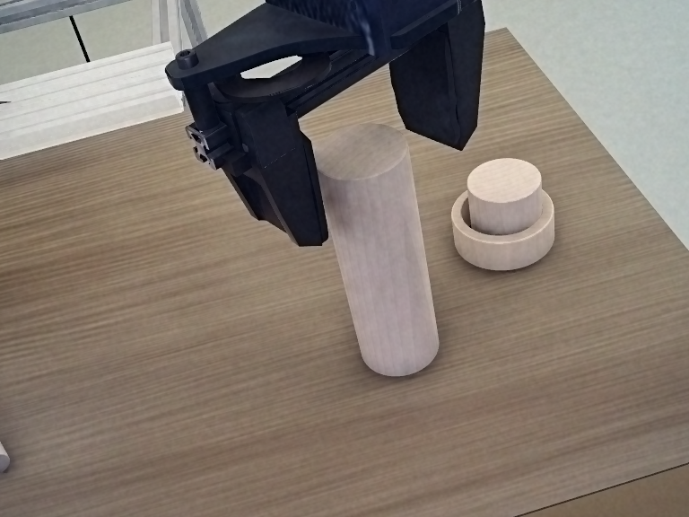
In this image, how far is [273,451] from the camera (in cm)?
28.9

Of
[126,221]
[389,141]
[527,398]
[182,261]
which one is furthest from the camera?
[126,221]

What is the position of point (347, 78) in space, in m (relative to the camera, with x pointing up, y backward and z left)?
(0.050, -0.232, -0.001)

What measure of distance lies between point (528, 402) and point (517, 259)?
0.07 meters

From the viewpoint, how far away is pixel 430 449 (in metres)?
0.28

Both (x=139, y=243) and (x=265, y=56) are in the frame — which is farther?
(x=139, y=243)

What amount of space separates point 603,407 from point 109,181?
0.28 metres

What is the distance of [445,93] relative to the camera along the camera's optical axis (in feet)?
0.82

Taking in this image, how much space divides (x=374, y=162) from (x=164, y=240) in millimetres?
171

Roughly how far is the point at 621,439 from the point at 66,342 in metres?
0.22

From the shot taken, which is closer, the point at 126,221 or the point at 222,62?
the point at 222,62

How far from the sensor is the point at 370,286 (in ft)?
0.90

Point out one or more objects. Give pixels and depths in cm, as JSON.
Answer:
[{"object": "wooden cylinder", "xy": [490, 184], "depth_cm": 32.9}, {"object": "long cylinder", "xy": [378, 160], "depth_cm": 25.0}, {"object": "ring", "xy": [500, 250], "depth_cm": 32.7}]

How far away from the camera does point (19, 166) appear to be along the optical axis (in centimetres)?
46.8

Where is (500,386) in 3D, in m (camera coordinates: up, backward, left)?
(-0.045, -0.292, -0.055)

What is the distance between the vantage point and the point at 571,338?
0.30 m

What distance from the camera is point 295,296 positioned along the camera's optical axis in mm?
346

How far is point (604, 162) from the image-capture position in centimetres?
37.4
